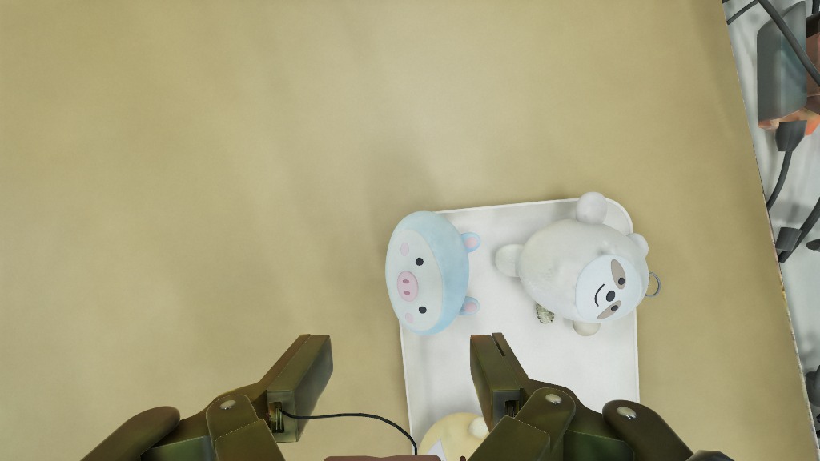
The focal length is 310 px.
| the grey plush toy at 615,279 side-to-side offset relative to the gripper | right 14.7 centimetres |
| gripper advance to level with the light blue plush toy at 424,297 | 7.7 centimetres |
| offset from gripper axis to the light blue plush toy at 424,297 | right 1.3 centimetres and up 0.1 centimetres |
